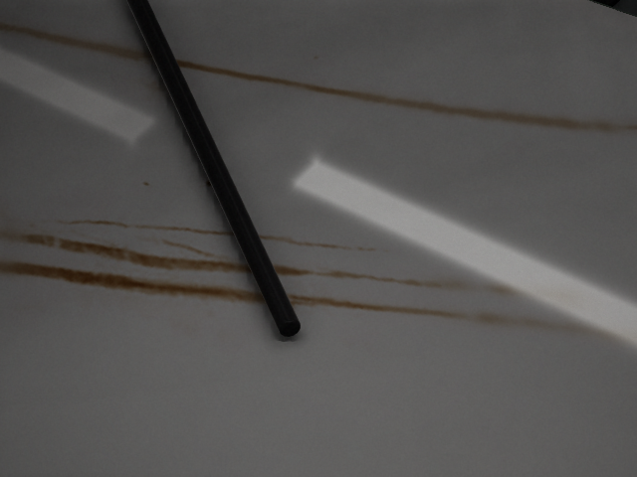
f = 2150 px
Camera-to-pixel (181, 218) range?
Its depth is about 57.5 cm.
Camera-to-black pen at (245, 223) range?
Its depth is about 56.4 cm.
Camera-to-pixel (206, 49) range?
Its depth is about 62.5 cm.
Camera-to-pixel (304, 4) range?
Its depth is about 63.8 cm.
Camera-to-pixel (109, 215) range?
Its depth is about 57.7 cm.
